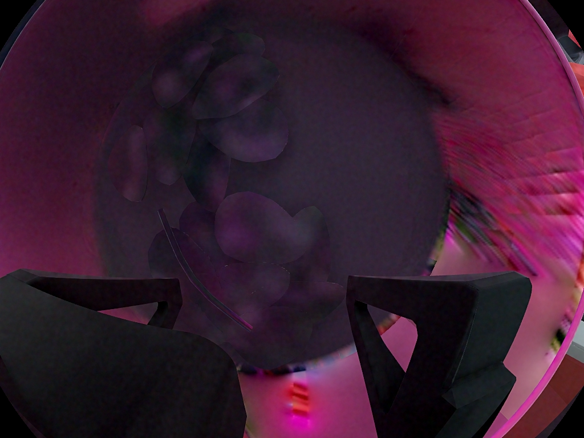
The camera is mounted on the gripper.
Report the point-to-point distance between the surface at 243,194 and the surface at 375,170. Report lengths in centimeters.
It comes to 8.3 cm.

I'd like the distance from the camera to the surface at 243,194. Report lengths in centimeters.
The camera is 12.0 cm from the surface at 243,194.

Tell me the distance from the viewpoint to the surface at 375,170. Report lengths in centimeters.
Close to 13.9 cm.

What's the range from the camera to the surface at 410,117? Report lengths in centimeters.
It's roughly 13.7 cm from the lens.

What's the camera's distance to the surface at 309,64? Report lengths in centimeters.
Estimated at 13.7 cm.

